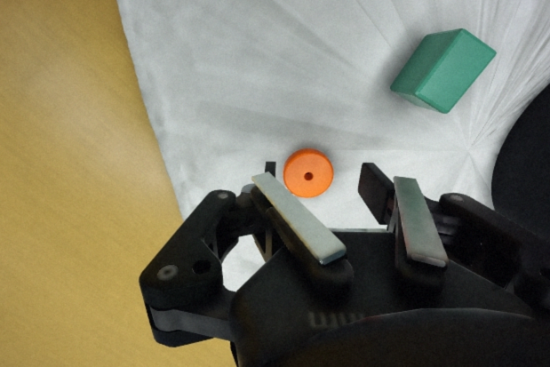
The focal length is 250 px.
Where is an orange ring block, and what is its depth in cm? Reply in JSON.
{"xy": [308, 182], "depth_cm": 18.1}
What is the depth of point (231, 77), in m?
0.165
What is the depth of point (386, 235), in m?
0.094
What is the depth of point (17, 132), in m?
0.186
